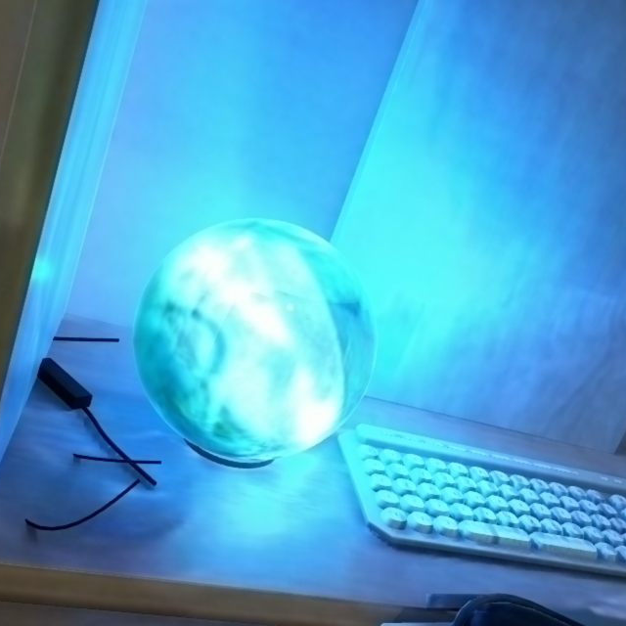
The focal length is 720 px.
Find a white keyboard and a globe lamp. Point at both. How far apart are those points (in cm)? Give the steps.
White keyboard: pixel (574, 531), depth ≈ 47.6 cm
Globe lamp: pixel (246, 362), depth ≈ 36.5 cm
Gap across the image ≈ 22.8 cm
Depth gap = 47.6 - 36.5 = 11.1 cm
Distance = sqrt(gap across the image^2 + depth gap^2) = sqrt(22.8^2 + 11.1^2) = 25.4 cm
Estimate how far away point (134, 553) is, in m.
0.32
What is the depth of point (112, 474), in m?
0.37
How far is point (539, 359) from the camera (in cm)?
60.4
